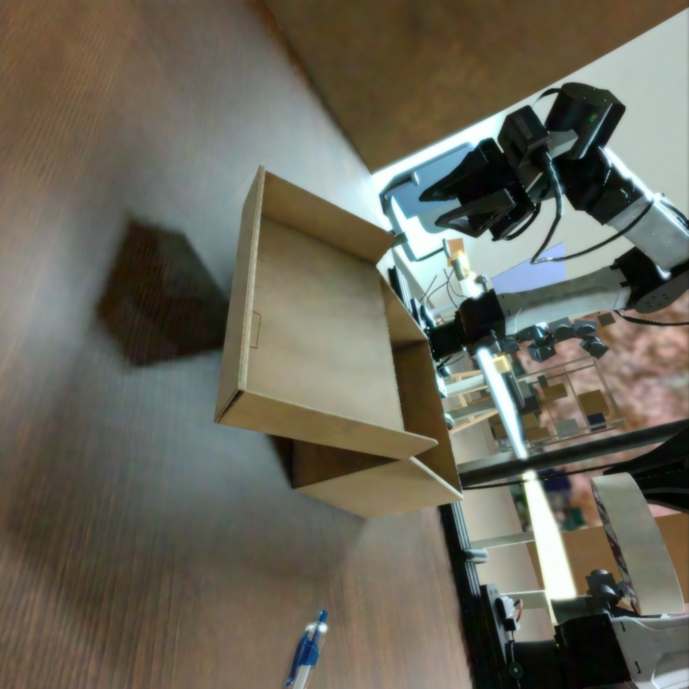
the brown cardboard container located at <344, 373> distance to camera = 11.8 in.
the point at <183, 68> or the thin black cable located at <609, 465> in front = The point at <183, 68>.
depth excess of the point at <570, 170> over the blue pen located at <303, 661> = 9.5 in.
